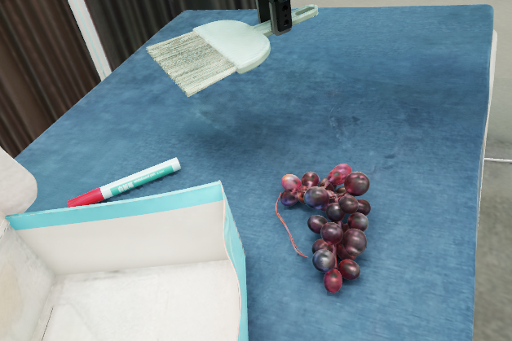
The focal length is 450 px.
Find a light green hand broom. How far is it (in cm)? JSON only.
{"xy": [217, 57], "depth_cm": 45.4}
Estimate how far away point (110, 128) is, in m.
0.663
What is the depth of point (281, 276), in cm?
40.7
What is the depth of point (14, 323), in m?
0.381
